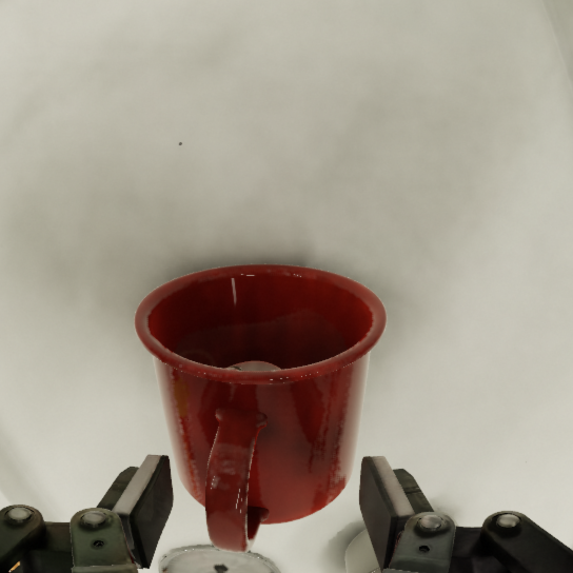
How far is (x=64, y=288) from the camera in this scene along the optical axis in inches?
7.61

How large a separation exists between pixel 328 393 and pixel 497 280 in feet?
0.43

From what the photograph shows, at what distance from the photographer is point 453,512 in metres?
0.27

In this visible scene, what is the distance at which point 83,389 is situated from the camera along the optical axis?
21.3 cm

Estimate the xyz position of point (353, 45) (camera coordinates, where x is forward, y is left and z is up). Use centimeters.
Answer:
(16.3, -3.2, 10.8)

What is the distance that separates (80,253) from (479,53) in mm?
225

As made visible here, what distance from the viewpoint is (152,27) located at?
0.15m

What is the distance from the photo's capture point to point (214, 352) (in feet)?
0.64

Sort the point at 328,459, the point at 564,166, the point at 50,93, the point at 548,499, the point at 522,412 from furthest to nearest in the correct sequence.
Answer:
the point at 548,499 > the point at 522,412 > the point at 564,166 > the point at 50,93 > the point at 328,459

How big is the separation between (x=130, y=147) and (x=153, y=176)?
18 mm

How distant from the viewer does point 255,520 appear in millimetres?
134

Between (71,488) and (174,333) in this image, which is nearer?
(174,333)

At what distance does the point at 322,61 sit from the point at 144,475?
0.580 ft

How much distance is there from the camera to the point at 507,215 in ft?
0.64

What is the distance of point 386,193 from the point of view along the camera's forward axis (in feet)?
0.61

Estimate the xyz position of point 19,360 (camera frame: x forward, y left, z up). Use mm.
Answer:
(207, 154, -52)

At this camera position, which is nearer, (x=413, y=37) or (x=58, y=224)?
(x=413, y=37)
